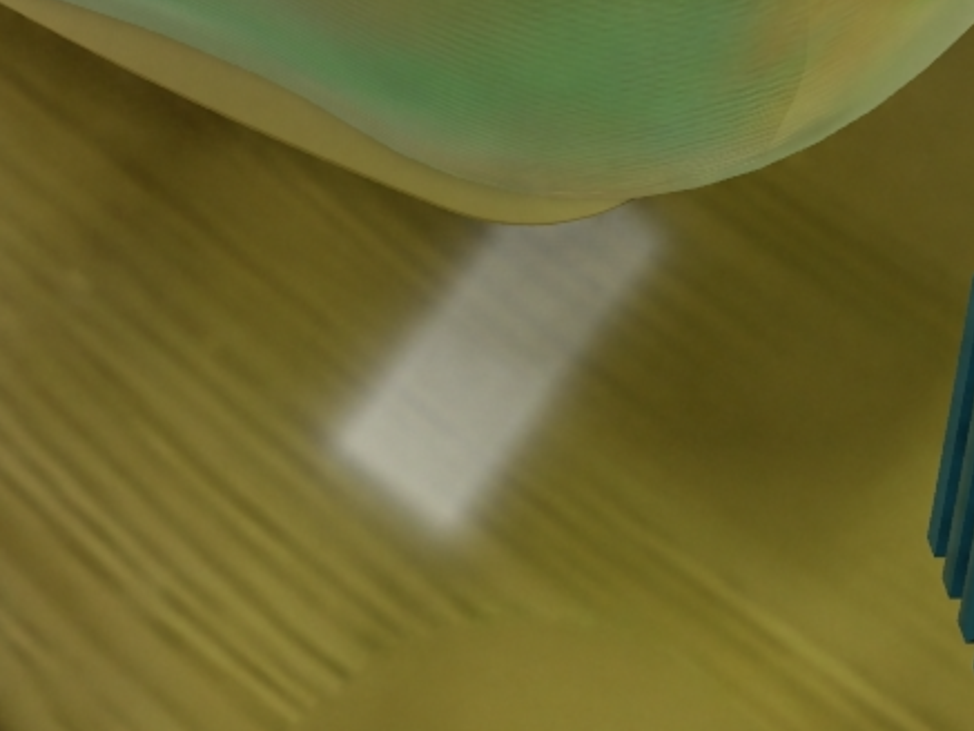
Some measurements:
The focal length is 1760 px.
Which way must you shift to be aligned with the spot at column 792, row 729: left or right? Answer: right
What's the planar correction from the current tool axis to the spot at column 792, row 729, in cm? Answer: right: 6.4 cm and down: 15.8 cm
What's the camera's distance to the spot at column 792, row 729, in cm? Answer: 30.2 cm
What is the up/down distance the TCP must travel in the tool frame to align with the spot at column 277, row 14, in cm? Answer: up: 1.5 cm
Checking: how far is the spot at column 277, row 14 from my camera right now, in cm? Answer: 12.7 cm
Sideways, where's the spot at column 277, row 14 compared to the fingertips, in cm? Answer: left: 0.7 cm
